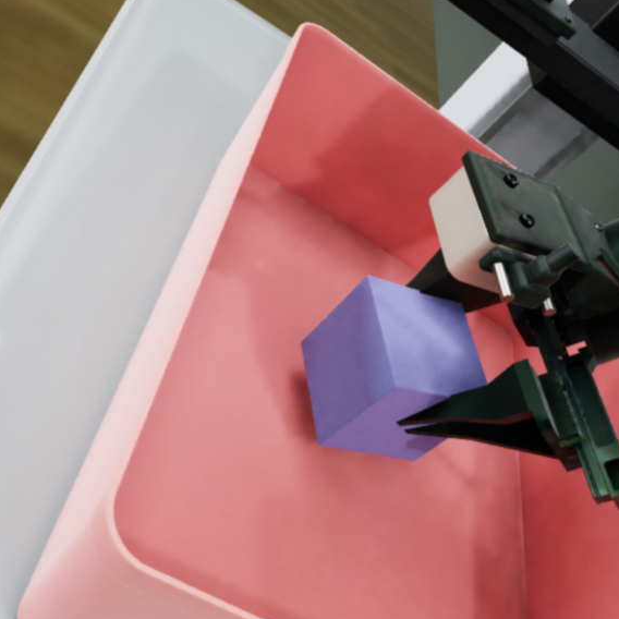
<question>camera-to-spot at (469, 493) minus camera-to-spot at (129, 398)?</question>
<answer>In this image, the spot at (469, 493) is behind the spot at (129, 398) by roughly 153 mm.</answer>
<question>Estimate the camera's range to the purple block at (375, 350).</question>
<answer>Looking through the camera, the purple block at (375, 350) is about 336 mm away.</answer>
<question>Which is farther from the spot the photo was taken from, the spot at (300, 528) or the spot at (484, 494)?</question>
<answer>Comparing how far the spot at (300, 528) and the spot at (484, 494) are from the camera, the farther is the spot at (484, 494).</answer>
<question>Estimate the true distance between the purple block at (375, 350) and the spot at (339, 587).</question>
<answer>The real-world distance between the purple block at (375, 350) and the spot at (339, 587) is approximately 106 mm.</answer>
<question>Find the real distance, not the image one, between the spot at (484, 494) and the spot at (599, 70).</question>
<answer>The spot at (484, 494) and the spot at (599, 70) are 561 mm apart.</answer>
<question>From the camera's point of view, is the spot at (599, 70) or the spot at (339, 587) farther away?</question>
<answer>Of the spot at (339, 587) and the spot at (599, 70), the camera is farther from the spot at (599, 70).</answer>
<question>Depth estimate for the spot at (100, 38), please.</question>
<answer>The z-distance from the camera to the spot at (100, 38) is 1723 mm.</answer>
